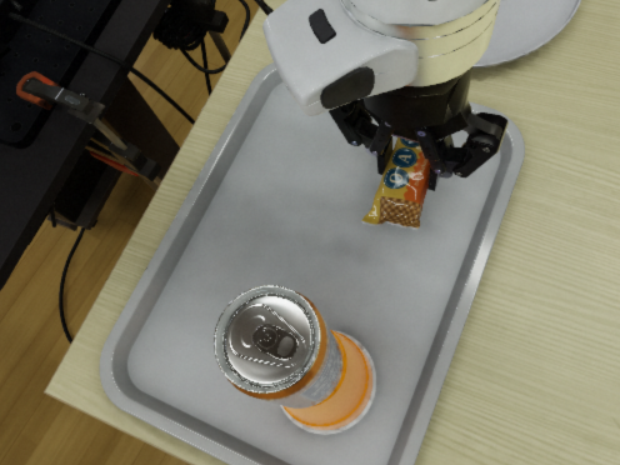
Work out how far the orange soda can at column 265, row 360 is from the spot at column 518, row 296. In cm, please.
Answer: 30.4cm
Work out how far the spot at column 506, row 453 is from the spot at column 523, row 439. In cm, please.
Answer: 1.8cm
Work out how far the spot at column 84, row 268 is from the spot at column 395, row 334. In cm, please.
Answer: 112.9cm
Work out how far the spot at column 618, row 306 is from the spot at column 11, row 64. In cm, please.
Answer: 64.6cm
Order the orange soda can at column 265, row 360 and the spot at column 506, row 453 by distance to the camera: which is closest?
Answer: The orange soda can at column 265, row 360, I think.
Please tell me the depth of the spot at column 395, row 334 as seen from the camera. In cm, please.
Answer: The spot at column 395, row 334 sits about 46.4cm away.
